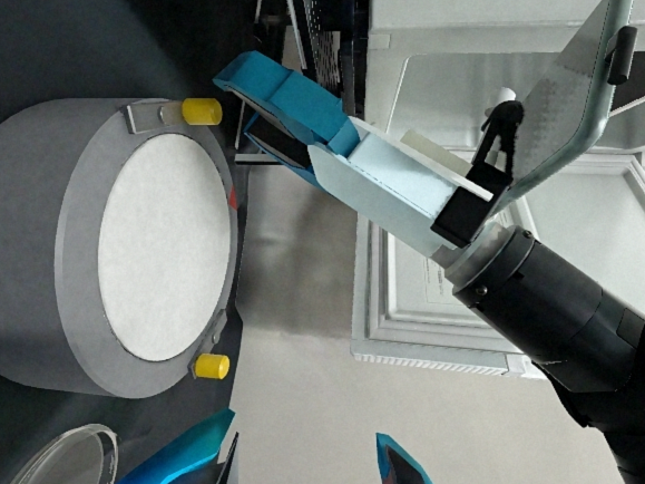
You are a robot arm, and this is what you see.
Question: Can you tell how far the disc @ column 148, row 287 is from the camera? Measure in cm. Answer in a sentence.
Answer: Along the camera's viewing axis, the disc @ column 148, row 287 is 20.8 cm out.

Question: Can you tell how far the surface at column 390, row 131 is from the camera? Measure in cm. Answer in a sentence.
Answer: Along the camera's viewing axis, the surface at column 390, row 131 is 50.8 cm out.

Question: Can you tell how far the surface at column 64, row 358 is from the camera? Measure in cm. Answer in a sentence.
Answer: Along the camera's viewing axis, the surface at column 64, row 358 is 16.0 cm out.

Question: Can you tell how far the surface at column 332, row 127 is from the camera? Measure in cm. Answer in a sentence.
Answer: Along the camera's viewing axis, the surface at column 332, row 127 is 17.3 cm out.

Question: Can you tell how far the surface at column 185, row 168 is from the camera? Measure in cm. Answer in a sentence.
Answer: Along the camera's viewing axis, the surface at column 185, row 168 is 24.2 cm out.

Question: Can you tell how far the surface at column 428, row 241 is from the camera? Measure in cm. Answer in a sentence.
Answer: Along the camera's viewing axis, the surface at column 428, row 241 is 19.8 cm out.

